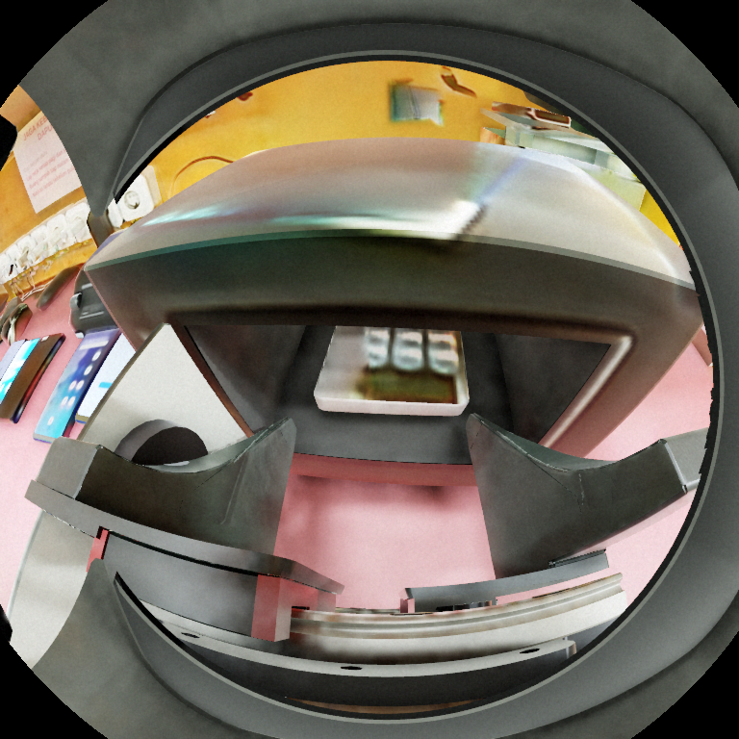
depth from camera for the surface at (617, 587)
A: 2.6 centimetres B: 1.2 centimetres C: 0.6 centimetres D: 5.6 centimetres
A
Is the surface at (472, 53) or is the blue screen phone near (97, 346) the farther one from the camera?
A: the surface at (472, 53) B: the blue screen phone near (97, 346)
B
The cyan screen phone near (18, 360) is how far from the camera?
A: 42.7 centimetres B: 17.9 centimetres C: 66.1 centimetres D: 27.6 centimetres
D
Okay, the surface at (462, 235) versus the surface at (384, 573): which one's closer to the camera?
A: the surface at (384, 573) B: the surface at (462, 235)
B
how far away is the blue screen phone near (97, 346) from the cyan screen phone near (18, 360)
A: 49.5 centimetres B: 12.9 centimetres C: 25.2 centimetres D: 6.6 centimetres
C
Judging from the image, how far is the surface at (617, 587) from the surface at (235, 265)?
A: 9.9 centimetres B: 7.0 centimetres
A
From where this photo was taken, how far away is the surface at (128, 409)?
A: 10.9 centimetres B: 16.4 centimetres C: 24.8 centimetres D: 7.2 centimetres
D
